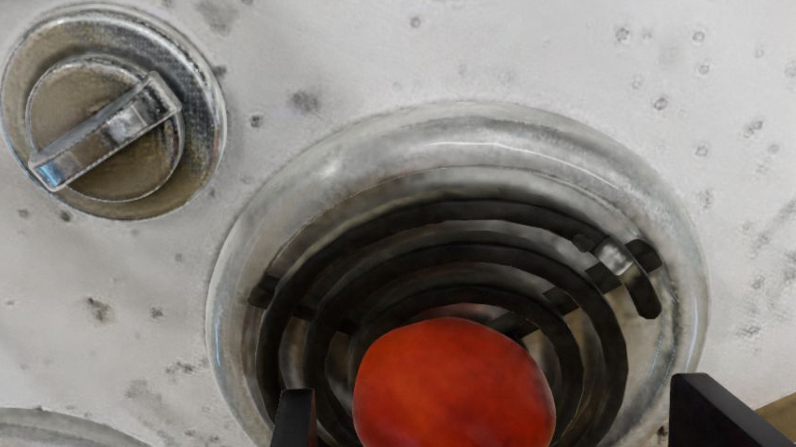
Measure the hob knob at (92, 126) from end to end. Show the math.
Real span ~ 3.5 cm
Edge pixels: (26, 126), (184, 126)
Span in the image = 184 - 26 = 158 px
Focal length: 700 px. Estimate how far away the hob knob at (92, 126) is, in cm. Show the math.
Distance from the camera = focal length * real span / span in the image = 700 * 3.5 / 158 = 15.5 cm
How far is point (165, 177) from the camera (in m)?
0.162
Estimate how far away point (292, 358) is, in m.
0.193
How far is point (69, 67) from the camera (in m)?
0.149
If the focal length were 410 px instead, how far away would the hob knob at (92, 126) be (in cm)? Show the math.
Distance from the camera = focal length * real span / span in the image = 410 * 3.5 / 158 = 9.1 cm
